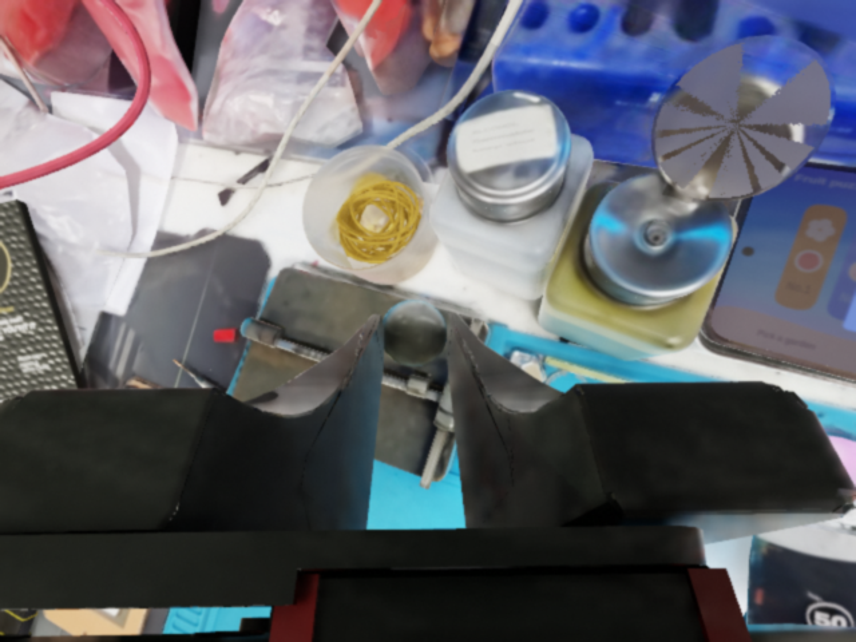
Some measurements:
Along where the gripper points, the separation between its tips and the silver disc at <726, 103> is 1.2 inches.
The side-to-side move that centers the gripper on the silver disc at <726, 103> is 3.5 inches to the right.
